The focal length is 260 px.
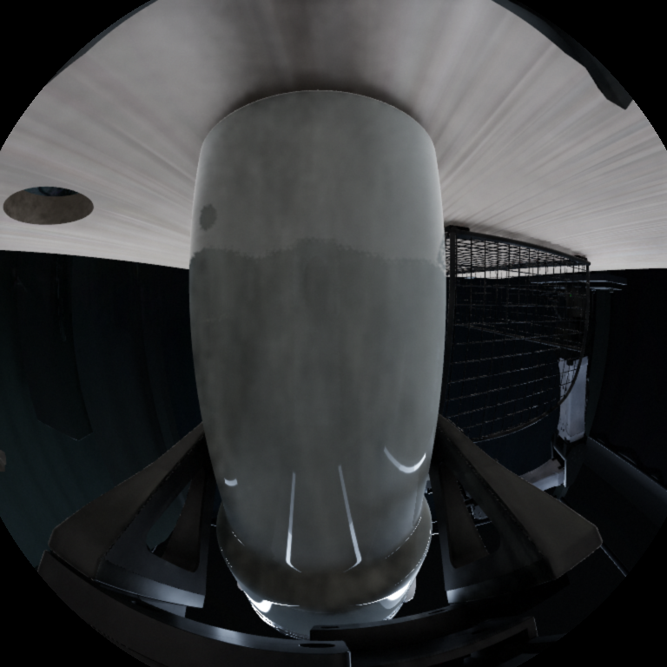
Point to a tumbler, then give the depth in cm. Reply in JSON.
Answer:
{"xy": [312, 244], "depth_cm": 4.3}

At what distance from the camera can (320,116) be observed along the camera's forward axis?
1.54 inches

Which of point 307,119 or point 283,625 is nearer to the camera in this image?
point 307,119

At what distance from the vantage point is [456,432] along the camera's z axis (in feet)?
0.260

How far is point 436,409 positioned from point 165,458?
0.268ft

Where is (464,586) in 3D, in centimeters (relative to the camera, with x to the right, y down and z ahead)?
(4.2, 8.1, 4.8)

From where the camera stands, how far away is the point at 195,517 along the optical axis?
0.070m

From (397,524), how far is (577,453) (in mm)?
634

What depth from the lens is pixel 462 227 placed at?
151 millimetres

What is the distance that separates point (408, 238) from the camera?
48mm

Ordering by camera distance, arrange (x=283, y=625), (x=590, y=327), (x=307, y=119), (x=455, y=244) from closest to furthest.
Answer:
1. (x=307, y=119)
2. (x=283, y=625)
3. (x=455, y=244)
4. (x=590, y=327)

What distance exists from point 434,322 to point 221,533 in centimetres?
10.9

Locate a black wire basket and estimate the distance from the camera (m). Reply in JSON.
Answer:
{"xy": [465, 233], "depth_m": 0.147}

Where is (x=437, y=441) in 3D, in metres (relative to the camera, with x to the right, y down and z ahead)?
(0.038, 0.039, 0.085)

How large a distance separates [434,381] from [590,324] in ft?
1.778

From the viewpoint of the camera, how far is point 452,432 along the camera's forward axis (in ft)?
0.259

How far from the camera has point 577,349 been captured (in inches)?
7.85

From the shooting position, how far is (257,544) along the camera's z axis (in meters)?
0.060

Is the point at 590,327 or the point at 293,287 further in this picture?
the point at 590,327
